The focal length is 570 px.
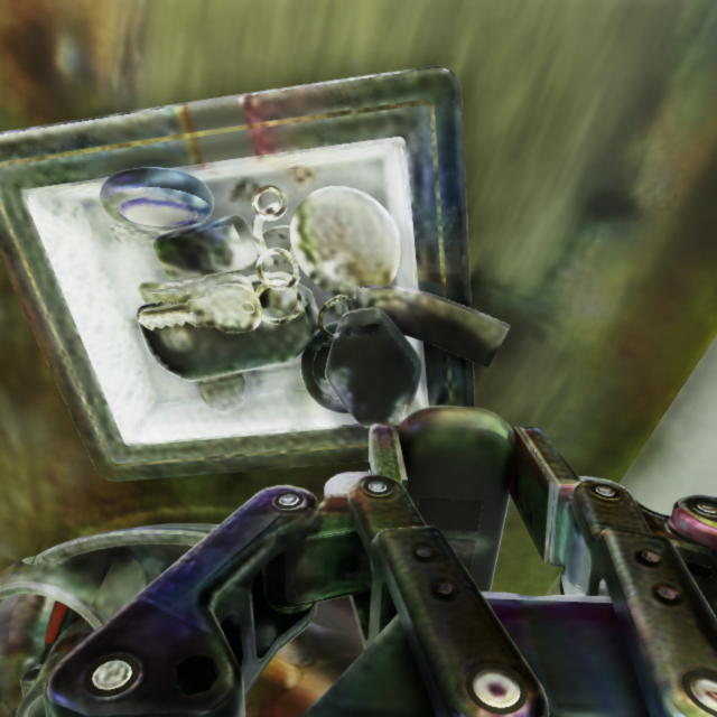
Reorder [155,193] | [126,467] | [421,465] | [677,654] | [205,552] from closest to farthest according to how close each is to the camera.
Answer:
[677,654] → [205,552] → [421,465] → [155,193] → [126,467]

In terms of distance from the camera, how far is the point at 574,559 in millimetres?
123

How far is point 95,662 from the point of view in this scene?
0.240 ft

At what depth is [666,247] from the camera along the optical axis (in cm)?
21.5

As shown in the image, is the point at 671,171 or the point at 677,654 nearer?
the point at 677,654

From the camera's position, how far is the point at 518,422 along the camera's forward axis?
25.5 cm

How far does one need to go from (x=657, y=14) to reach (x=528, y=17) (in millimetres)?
40

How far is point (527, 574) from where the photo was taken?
300 mm

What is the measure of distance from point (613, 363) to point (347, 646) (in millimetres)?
210

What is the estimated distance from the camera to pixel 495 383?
24.6 cm

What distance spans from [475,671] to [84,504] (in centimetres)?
27.6

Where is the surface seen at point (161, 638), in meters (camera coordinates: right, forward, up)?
(-0.027, 0.077, -0.038)

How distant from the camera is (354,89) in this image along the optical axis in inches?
6.73

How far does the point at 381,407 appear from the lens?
21.4 centimetres

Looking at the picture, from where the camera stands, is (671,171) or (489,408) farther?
(489,408)

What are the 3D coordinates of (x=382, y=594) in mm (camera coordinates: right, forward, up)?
(4, 95, -39)

